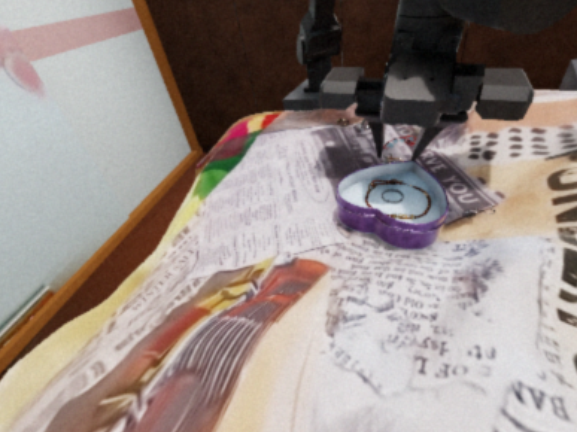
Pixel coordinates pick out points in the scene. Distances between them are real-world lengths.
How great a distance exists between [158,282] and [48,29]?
51.16 inches

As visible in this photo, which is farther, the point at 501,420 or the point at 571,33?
the point at 571,33

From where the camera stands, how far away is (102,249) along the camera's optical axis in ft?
3.943

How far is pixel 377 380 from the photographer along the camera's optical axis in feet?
0.581

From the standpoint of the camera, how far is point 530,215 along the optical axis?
27.7cm

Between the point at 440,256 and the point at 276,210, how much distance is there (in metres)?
0.173

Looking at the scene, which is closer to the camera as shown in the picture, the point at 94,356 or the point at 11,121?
the point at 94,356

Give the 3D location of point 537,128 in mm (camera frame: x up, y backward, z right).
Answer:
(97, -339, 267)

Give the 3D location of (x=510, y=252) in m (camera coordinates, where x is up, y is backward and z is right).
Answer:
(-0.027, -0.240, 0.168)

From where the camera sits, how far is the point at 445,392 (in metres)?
0.163

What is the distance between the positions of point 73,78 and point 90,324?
4.113 ft

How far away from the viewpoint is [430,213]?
0.296 meters

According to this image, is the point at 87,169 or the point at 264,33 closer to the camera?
the point at 87,169

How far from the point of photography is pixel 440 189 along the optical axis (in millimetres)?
304

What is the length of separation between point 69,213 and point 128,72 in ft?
2.598

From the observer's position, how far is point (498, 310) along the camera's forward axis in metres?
0.195

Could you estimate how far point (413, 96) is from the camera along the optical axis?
0.780ft
